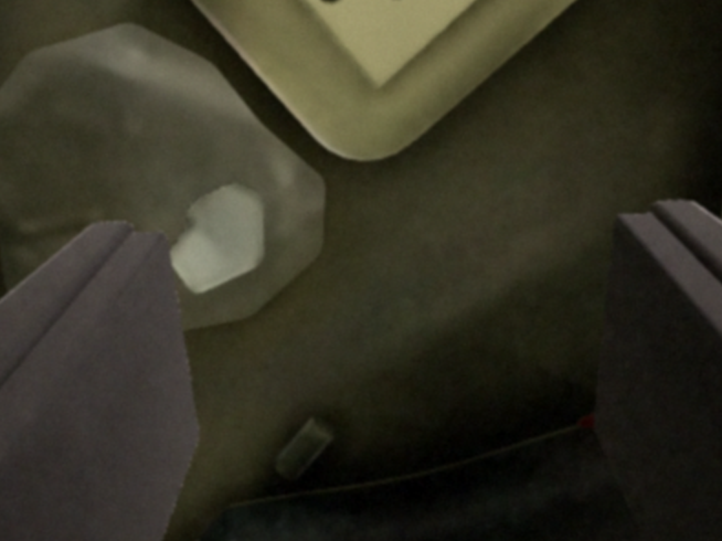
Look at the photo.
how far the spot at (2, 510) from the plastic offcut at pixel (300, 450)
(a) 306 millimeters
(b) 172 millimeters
(b)
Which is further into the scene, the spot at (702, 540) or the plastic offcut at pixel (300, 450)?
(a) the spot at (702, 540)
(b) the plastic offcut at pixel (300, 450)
(b)
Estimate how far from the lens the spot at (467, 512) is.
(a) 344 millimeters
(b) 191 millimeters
(b)
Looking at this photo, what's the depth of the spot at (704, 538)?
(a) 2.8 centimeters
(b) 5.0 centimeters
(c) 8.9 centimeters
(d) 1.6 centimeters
(b)
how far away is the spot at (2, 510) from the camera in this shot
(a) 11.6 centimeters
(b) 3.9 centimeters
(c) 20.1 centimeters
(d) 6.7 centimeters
(b)
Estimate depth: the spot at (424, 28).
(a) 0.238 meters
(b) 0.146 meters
(b)
